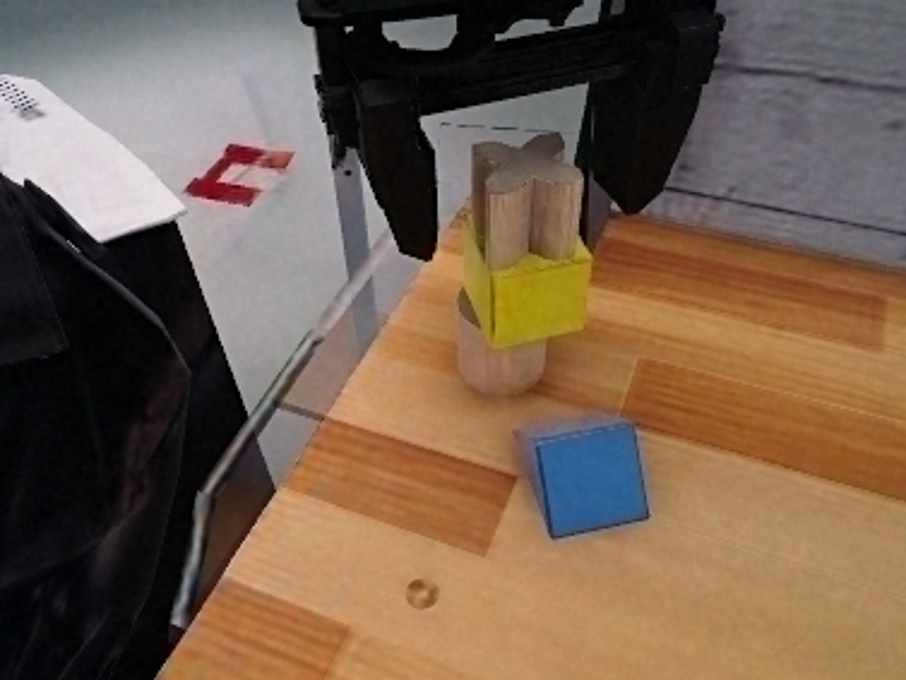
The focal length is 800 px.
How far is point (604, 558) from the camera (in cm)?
21.8
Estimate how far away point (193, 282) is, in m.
0.448
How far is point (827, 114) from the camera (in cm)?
27.0
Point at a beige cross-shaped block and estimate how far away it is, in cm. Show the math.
Position in the image: (520, 203)
Endpoints: (520, 147), (535, 254)
Size in the image = √((535 − 520)² + (254 − 147)²) = 108 px
True size ≈ 2.8 cm
Distance from the camera = focal length × true size ÷ size in the image = 800 × 2.8 ÷ 108 = 20.7 cm
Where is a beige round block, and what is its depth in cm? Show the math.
Position in the image: (491, 366)
Endpoints: (457, 330), (537, 381)
Size in the image = √((537 − 457)² + (381 − 330)²) = 95 px
True size ≈ 3.1 cm
Distance from the camera = focal length × true size ÷ size in the image = 800 × 3.1 ÷ 95 = 26.1 cm
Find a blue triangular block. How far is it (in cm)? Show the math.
Position in the image: (597, 467)
Endpoints: (571, 418), (594, 530)
Size in the image = √((594 − 571)² + (530 − 418)²) = 114 px
True size ≈ 3.3 cm
Distance from the camera = focal length × true size ÷ size in the image = 800 × 3.3 ÷ 114 = 23.2 cm
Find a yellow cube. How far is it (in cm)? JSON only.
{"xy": [527, 291], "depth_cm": 21.9}
